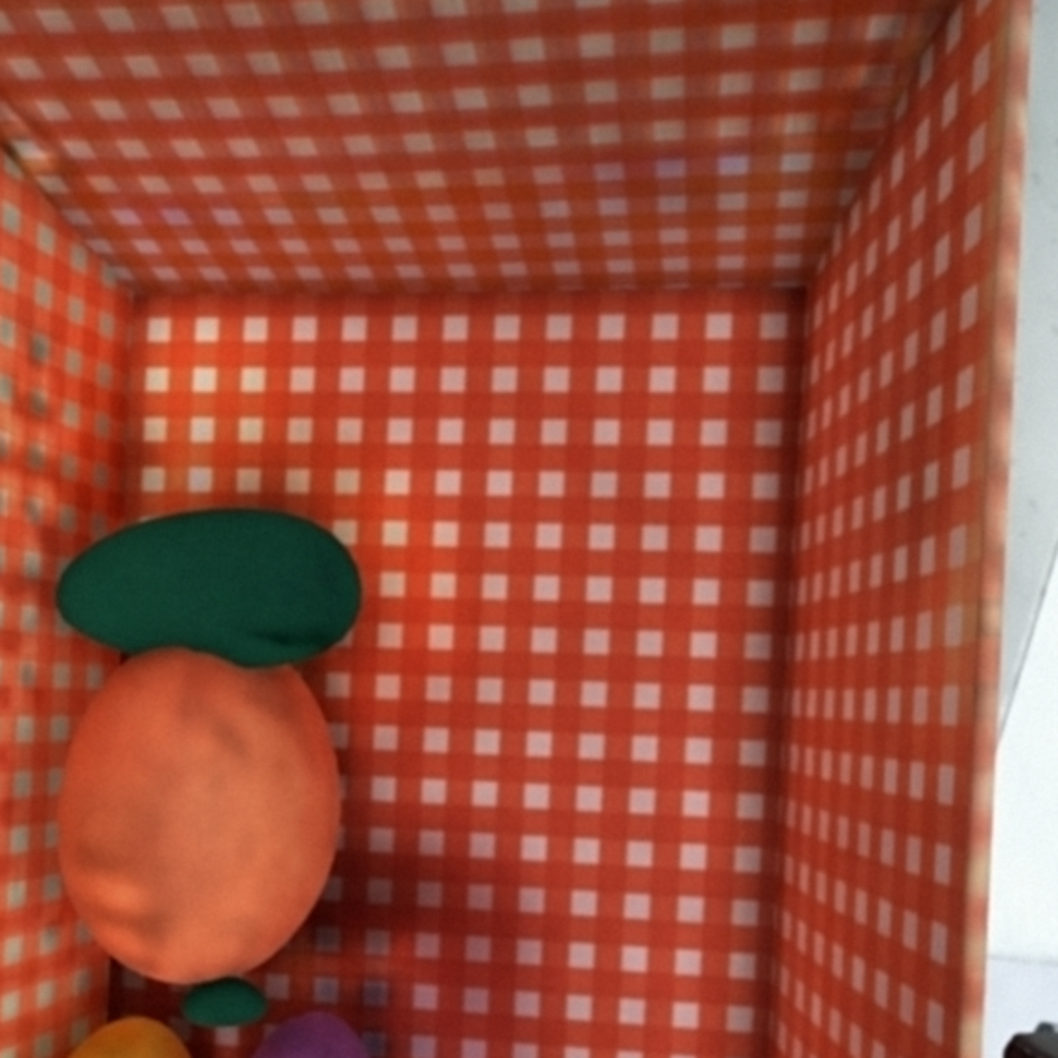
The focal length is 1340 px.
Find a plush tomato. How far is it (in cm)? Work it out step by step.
Location: (164, 854)
Endpoints: (209, 508), (209, 1026)
Size in pixels = 1026 - 508 = 518 px
True size: about 9.7 cm
Depth = focal length * true size / size in pixels = 1340 * 9.7 / 518 = 25.1 cm
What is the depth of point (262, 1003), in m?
0.251
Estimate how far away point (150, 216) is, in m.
0.263
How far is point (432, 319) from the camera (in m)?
0.281
